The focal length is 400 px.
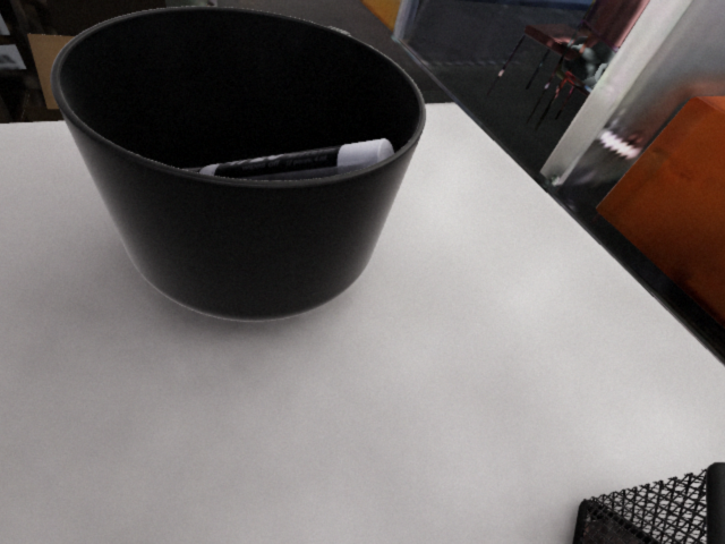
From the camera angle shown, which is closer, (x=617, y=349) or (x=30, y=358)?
(x=30, y=358)

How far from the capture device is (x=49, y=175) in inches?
8.27

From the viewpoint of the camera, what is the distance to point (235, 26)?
7.18 inches

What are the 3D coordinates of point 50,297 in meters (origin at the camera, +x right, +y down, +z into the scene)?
(-0.133, 0.011, 0.166)

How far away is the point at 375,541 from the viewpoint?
13.4 cm

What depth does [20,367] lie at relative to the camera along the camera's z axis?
14.6 centimetres

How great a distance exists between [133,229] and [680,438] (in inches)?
9.55

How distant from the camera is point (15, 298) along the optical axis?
16.2 cm

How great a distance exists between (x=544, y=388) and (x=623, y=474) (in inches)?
1.67

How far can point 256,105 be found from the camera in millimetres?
212

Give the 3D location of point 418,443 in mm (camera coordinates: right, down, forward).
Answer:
(22, 68, 158)

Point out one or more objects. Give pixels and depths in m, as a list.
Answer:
- black mug [194, 112]: 0.199 m
- black wire mesh holder [715, 526]: 0.099 m

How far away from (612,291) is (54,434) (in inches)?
10.90

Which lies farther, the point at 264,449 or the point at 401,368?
the point at 401,368

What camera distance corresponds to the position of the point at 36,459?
5.07 inches

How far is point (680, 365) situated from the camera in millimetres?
211

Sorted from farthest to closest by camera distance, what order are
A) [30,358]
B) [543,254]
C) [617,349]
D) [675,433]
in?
[543,254] → [617,349] → [675,433] → [30,358]

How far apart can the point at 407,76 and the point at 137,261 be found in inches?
5.15
